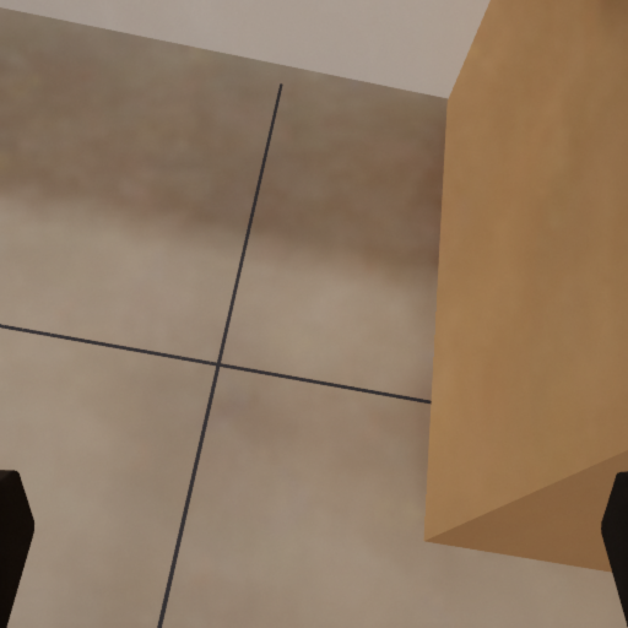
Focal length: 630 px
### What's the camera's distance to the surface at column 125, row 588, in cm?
70 centimetres.

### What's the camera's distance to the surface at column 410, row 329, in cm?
89 centimetres.

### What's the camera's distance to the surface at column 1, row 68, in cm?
100 centimetres.

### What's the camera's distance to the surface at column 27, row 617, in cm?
67 centimetres.

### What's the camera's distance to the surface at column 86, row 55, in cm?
104 centimetres.

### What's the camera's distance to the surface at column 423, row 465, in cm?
80 centimetres.

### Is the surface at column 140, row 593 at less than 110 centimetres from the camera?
Yes.

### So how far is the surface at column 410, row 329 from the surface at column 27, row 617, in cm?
58 centimetres.

